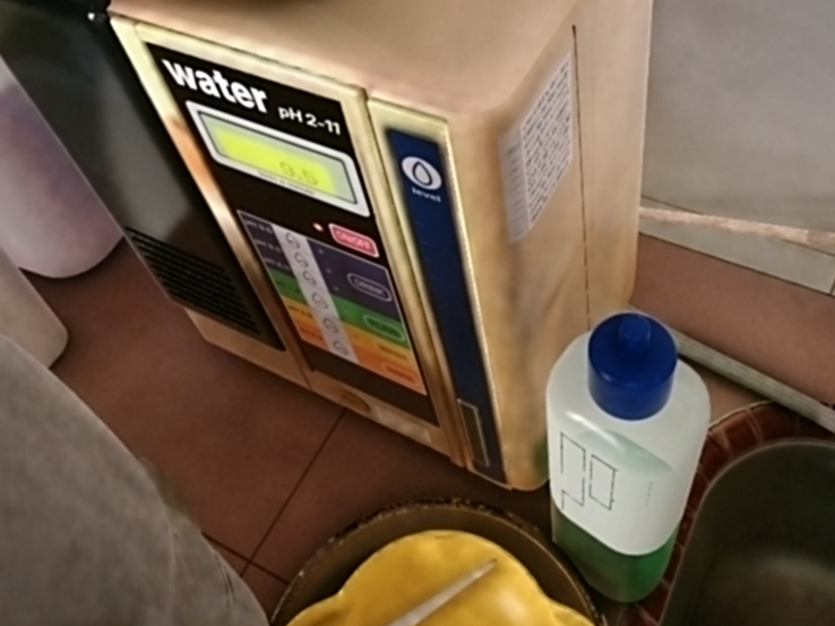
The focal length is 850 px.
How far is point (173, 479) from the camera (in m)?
0.482
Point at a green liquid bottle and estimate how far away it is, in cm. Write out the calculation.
Pixel: (605, 497)
Edges: (548, 448), (690, 490)
Apparent size = sqrt((690 - 548)^2 + (490 - 448)^2) = 148 px
Real size ≈ 5.6 cm
Distance = focal length * real size / apparent size = 850 * 5.6 / 148 = 32.2 cm
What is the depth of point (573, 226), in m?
0.316
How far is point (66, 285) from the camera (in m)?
0.580
